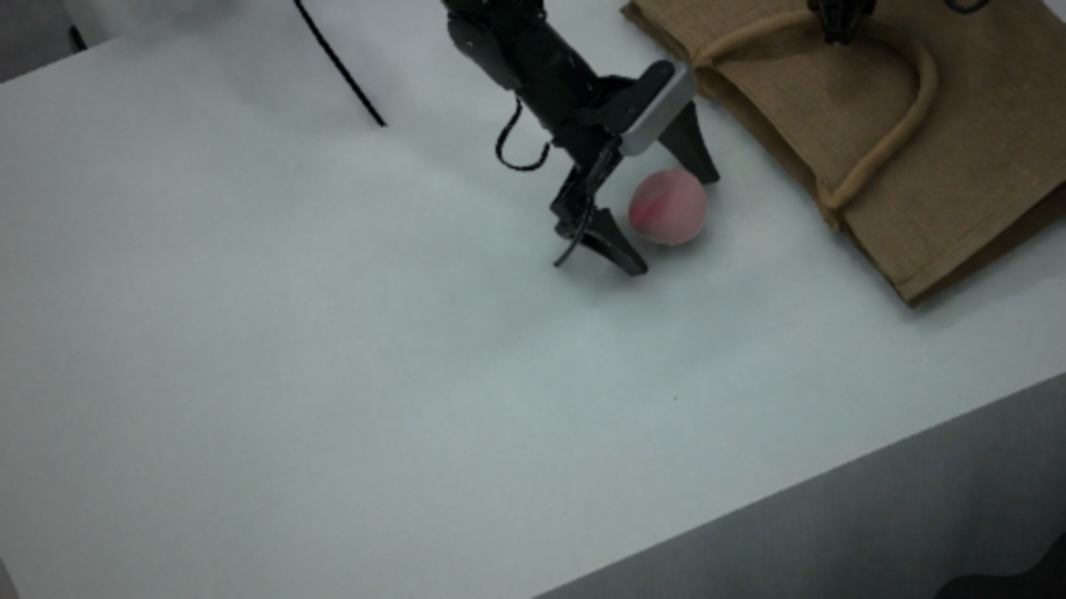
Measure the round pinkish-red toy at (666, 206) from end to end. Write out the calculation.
Actual span ~ 6.3 cm
Opposite edges: (628, 206), (707, 206)
Span in the image = 707 - 628 = 79 px
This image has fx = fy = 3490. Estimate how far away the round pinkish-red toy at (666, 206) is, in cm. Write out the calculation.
Depth = focal length * actual span / span in the image = 3490 * 6.3 / 79 = 278.3 cm
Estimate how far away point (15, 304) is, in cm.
278.7
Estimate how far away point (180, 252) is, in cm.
281.0
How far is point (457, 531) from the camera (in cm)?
266.0
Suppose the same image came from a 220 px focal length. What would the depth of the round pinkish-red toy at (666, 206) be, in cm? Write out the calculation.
Depth = focal length * actual span / span in the image = 220 * 6.3 / 79 = 17.5 cm
